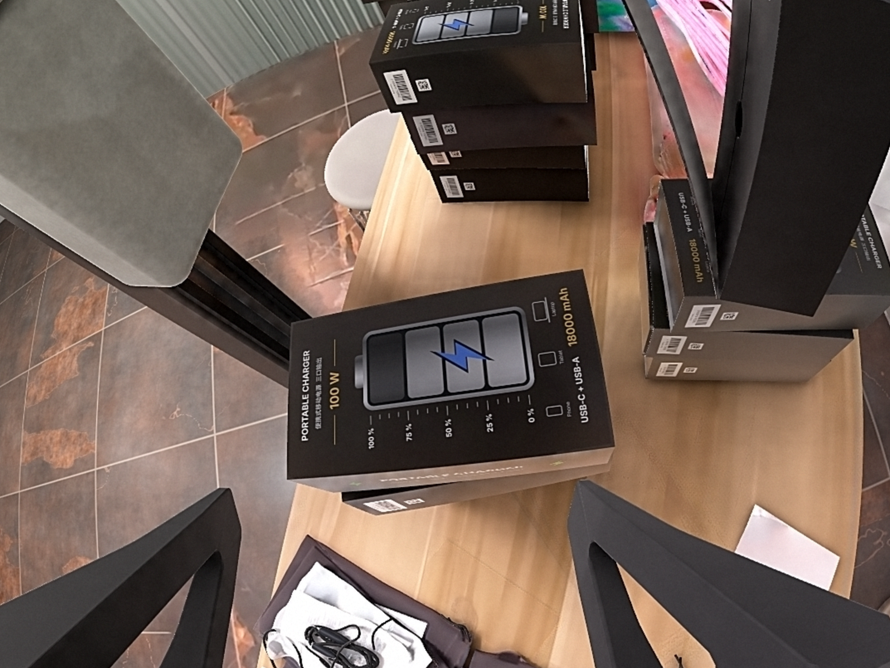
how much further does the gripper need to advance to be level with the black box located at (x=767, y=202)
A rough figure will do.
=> ~11 cm
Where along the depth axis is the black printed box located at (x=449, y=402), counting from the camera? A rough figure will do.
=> ~27 cm
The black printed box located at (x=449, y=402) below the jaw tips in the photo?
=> no
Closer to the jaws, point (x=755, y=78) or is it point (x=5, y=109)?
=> point (x=755, y=78)
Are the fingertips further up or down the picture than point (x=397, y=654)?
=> up
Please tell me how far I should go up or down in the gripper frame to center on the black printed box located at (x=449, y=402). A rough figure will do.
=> 6 cm down
